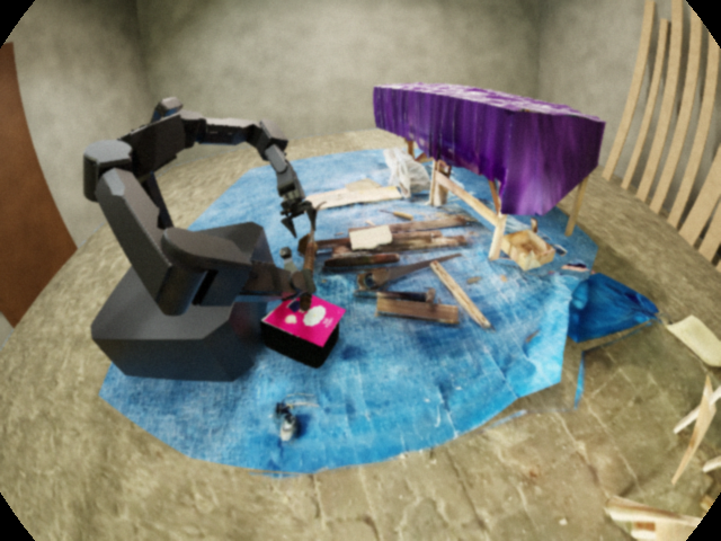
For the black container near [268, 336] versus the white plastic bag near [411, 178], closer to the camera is the black container.
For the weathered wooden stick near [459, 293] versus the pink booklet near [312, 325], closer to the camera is the pink booklet.
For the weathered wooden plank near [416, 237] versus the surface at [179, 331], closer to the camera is the surface at [179, 331].
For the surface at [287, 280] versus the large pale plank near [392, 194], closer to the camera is the surface at [287, 280].
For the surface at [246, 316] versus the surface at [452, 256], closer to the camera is the surface at [246, 316].
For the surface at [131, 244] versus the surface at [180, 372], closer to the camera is the surface at [131, 244].
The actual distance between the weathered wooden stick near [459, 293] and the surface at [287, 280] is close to six hundred thirty-eight millimetres.
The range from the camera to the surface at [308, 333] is eight hundred forty millimetres.
